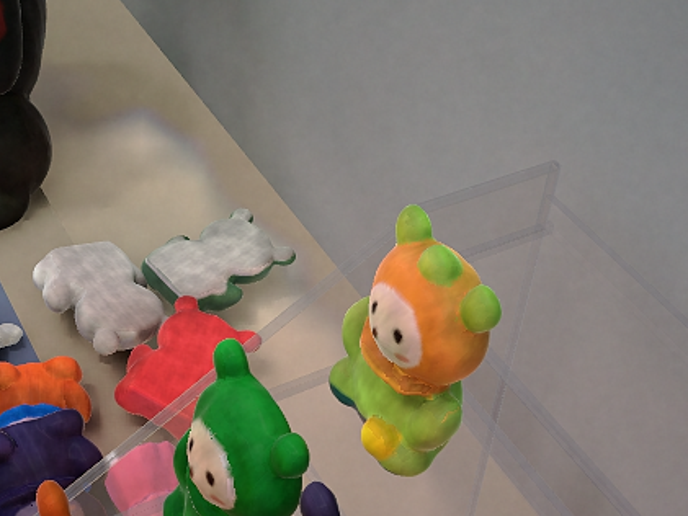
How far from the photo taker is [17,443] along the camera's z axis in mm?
355

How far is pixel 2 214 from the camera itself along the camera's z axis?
470 mm

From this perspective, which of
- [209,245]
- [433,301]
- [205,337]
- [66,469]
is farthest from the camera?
[209,245]

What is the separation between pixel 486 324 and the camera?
0.223 metres

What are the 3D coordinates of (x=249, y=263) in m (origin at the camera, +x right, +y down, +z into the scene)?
(-0.037, 0.002, 0.442)

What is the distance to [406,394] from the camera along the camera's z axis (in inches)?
9.50

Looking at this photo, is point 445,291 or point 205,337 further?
point 205,337

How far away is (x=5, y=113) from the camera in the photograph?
1.513 feet

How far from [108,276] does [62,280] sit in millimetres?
18

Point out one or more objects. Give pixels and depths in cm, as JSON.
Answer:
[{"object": "green bear", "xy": [236, 510], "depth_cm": 23.4}]

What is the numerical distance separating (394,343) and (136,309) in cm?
20.6

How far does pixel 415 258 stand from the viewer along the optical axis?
0.774 ft

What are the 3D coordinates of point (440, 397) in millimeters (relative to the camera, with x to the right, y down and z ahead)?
(21, 30, 240)

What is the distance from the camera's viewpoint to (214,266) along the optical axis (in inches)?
17.25

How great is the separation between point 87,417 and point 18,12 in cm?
15.9

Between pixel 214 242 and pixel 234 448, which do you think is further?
pixel 214 242

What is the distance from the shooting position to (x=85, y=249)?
435 mm

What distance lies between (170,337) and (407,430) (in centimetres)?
17.8
